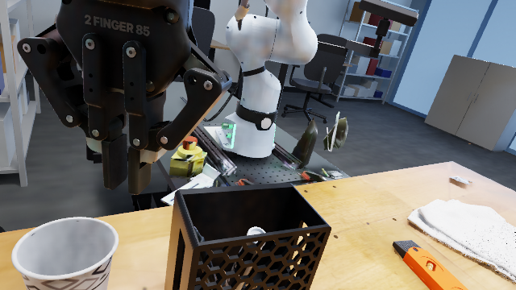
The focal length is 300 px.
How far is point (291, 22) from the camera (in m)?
0.743
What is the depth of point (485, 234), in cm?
57.5
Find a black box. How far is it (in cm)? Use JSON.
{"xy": [222, 235], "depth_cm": 33.2}
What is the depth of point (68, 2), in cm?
17.6
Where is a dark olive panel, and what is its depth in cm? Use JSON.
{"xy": [310, 139], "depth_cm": 95.0}
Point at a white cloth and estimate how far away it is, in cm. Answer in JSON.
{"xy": [484, 233], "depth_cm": 57.8}
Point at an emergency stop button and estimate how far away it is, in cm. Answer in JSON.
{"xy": [194, 157], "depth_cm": 81.8}
